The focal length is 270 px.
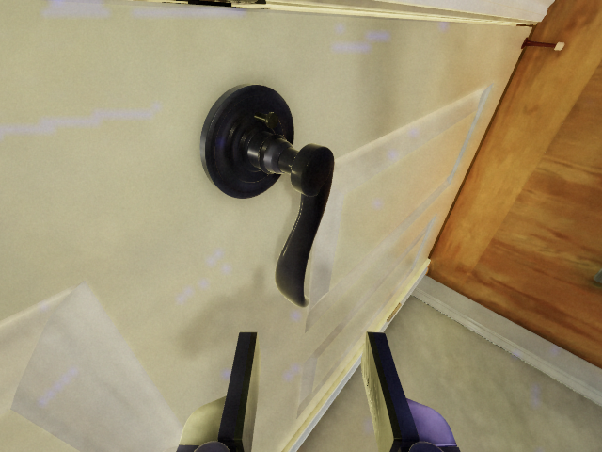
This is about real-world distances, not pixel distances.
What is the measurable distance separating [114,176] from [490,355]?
46.79 inches

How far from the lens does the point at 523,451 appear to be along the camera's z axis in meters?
0.723

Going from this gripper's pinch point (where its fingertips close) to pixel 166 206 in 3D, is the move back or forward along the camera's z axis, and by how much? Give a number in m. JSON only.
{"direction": "forward", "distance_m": 0.021}

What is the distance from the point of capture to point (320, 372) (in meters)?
0.567

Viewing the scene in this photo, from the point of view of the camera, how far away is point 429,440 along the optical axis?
0.079 meters

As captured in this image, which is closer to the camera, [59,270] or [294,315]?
[59,270]

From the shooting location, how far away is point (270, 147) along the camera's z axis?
139 millimetres

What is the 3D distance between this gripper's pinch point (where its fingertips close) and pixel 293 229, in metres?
0.062

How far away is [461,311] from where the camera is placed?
1.055 metres

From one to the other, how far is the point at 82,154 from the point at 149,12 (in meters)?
0.058

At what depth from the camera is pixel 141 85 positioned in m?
0.105

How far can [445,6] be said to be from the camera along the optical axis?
252mm

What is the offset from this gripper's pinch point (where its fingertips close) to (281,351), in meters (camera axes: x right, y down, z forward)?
(-0.030, 0.111, 0.229)

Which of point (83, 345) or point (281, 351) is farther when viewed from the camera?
point (281, 351)

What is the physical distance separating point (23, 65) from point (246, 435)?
133 millimetres

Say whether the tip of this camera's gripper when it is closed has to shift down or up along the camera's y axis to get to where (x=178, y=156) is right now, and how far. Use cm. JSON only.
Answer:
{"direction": "up", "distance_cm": 8.4}

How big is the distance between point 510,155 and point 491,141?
0.068 meters

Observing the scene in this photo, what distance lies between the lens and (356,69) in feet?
0.675

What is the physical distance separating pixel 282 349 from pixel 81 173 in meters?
0.306

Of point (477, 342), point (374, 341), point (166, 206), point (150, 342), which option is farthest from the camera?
point (477, 342)

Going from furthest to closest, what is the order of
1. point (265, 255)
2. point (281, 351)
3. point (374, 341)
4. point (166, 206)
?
point (281, 351) → point (265, 255) → point (166, 206) → point (374, 341)

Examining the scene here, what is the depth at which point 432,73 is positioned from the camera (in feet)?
1.048

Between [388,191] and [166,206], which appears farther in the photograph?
[388,191]

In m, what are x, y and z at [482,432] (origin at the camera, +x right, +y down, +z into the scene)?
(0.500, 0.574, 0.752)

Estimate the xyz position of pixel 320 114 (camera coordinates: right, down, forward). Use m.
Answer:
(0.013, -0.081, 0.196)

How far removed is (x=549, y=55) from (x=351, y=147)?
0.796 meters

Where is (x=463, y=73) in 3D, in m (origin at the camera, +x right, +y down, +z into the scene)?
(0.244, -0.229, 0.409)
